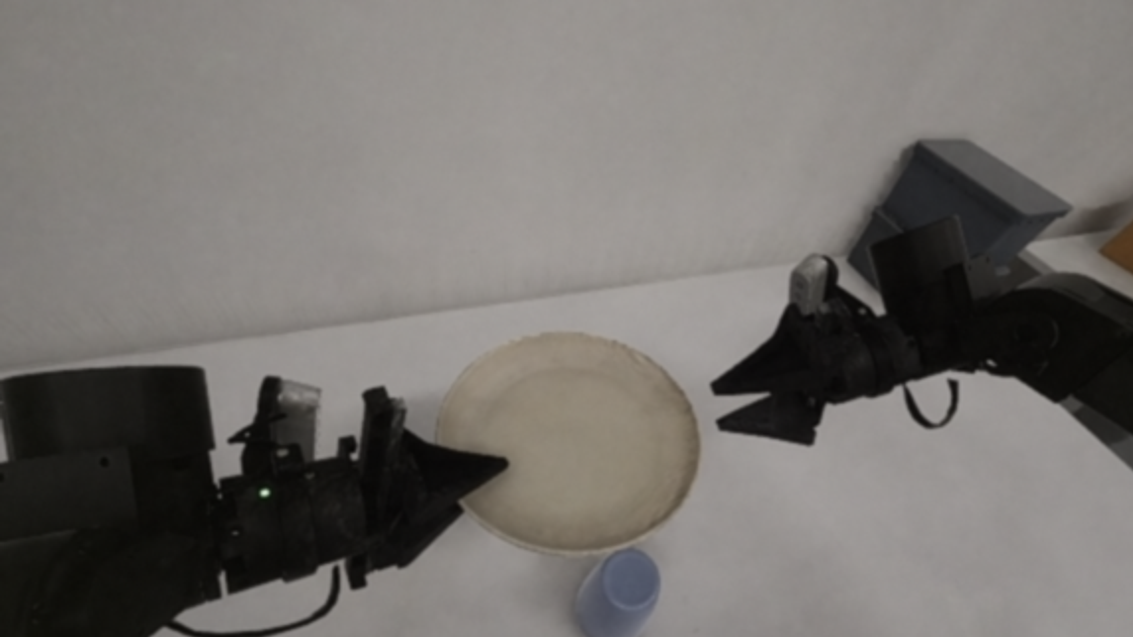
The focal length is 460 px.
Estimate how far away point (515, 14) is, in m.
0.465
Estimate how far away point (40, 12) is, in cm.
34.6
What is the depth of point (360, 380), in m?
0.605
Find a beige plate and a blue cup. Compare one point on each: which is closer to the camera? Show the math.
Beige plate: pixel (576, 481), depth ≈ 33.8 cm
Blue cup: pixel (613, 610), depth ≈ 40.4 cm
Comparison: 33.8 < 40.4
Answer: beige plate
